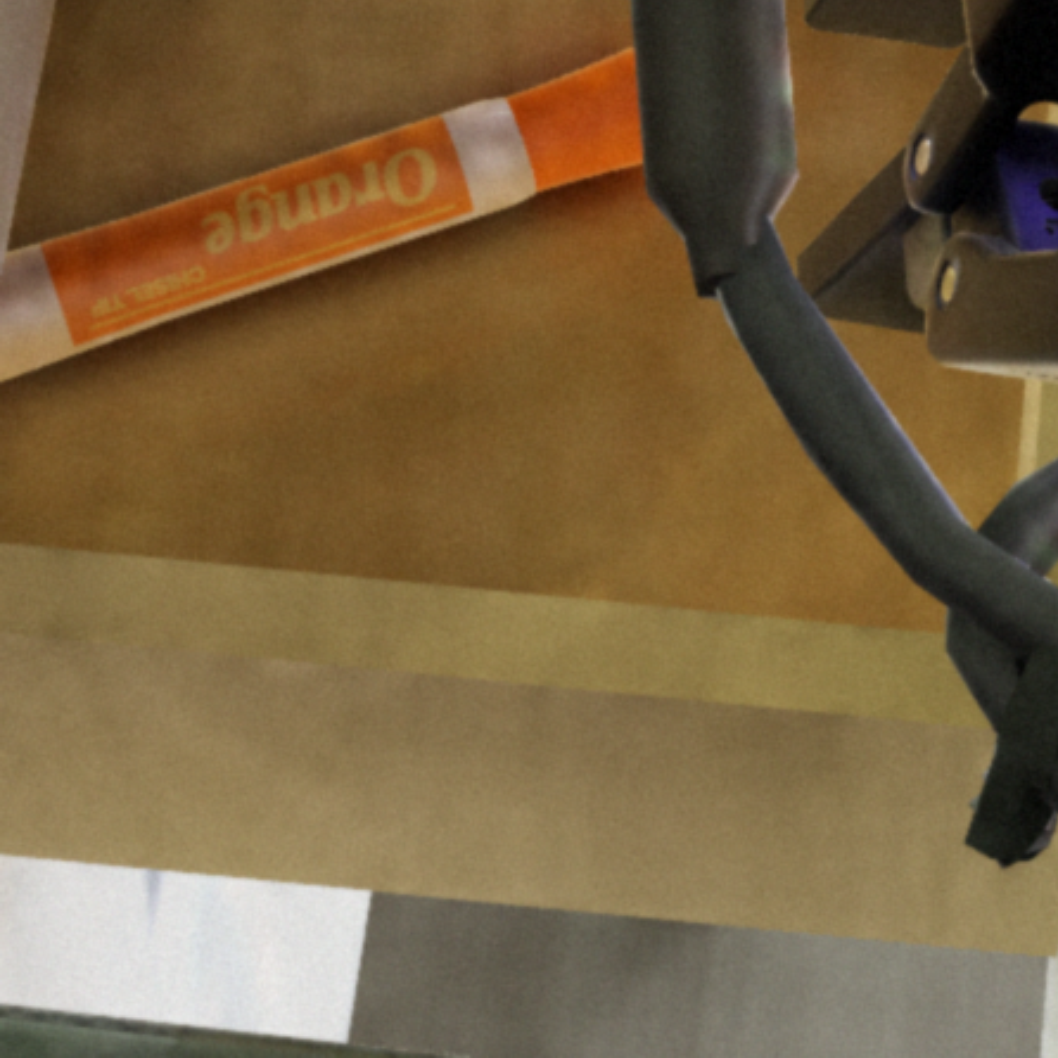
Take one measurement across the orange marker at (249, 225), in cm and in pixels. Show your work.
Actual span: about 1.6 cm
Edge pixels: (234, 182), (270, 284)
Apparent span = sqrt((270 - 234)^2 + (284 - 182)^2) = 108 px
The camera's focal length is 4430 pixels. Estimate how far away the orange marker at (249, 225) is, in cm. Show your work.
Distance = focal length * actual span / apparent span = 4430 * 1.6 / 108 = 65.6 cm
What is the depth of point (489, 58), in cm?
70.2
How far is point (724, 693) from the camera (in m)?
0.561
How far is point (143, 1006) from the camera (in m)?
0.870
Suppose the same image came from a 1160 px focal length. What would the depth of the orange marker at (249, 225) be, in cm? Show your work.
Distance = focal length * actual span / apparent span = 1160 * 1.6 / 108 = 17.2 cm
